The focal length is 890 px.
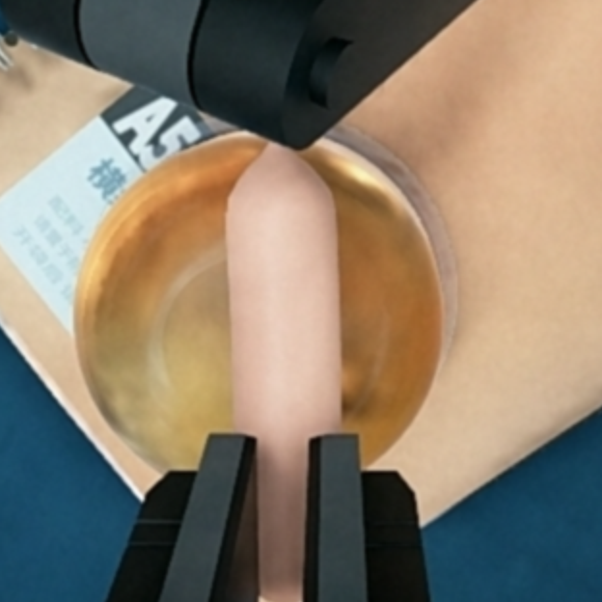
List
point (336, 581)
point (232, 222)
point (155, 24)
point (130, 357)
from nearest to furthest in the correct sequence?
point (155, 24)
point (336, 581)
point (232, 222)
point (130, 357)

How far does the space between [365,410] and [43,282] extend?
90 mm

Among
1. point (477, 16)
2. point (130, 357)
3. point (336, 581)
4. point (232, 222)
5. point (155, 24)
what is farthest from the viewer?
point (477, 16)

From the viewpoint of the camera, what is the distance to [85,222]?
0.686 feet

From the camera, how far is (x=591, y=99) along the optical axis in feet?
0.65

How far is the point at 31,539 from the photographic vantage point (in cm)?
23.2

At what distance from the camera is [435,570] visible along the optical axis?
229mm

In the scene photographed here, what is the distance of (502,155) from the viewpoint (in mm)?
201

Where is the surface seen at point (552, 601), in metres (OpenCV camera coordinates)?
(0.065, 0.078, 0.228)

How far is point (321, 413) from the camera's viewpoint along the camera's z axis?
11.9 centimetres

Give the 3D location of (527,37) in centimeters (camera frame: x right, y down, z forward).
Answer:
(5.1, -5.9, 19.6)

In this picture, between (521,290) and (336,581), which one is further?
(521,290)

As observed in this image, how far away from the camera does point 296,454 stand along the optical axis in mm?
118

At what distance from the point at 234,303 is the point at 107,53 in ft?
0.19

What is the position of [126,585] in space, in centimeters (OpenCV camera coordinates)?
(-1.9, 3.1, 9.9)

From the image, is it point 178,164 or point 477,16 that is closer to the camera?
point 178,164

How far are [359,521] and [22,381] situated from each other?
5.69 inches

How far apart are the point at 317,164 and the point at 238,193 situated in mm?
51

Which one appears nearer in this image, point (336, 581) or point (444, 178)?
point (336, 581)

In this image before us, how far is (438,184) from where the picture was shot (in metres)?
0.20

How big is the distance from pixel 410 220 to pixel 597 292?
0.06 m

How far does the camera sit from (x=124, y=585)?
0.326ft

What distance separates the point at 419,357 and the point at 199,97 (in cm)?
11.2
